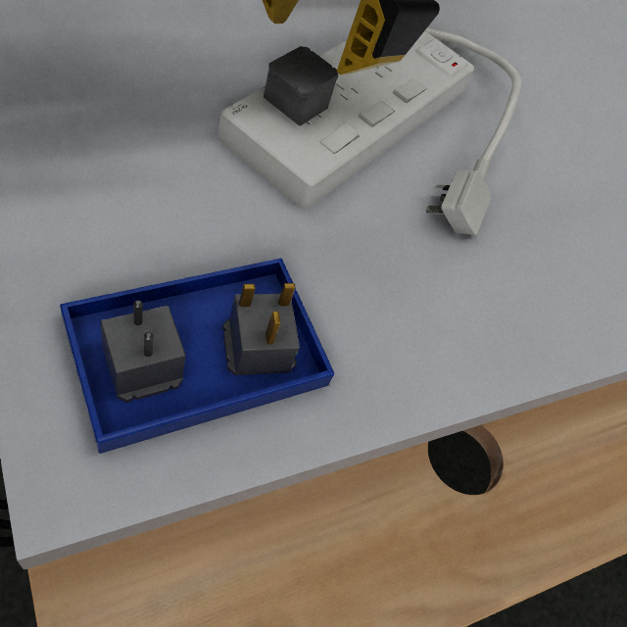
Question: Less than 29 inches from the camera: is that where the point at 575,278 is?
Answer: Yes.

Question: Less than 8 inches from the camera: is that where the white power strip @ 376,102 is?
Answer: No.

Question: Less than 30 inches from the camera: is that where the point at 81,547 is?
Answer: Yes.

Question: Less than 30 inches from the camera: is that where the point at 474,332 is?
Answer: Yes.

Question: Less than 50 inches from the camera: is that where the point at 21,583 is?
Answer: Yes.

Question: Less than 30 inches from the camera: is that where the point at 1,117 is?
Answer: Yes.

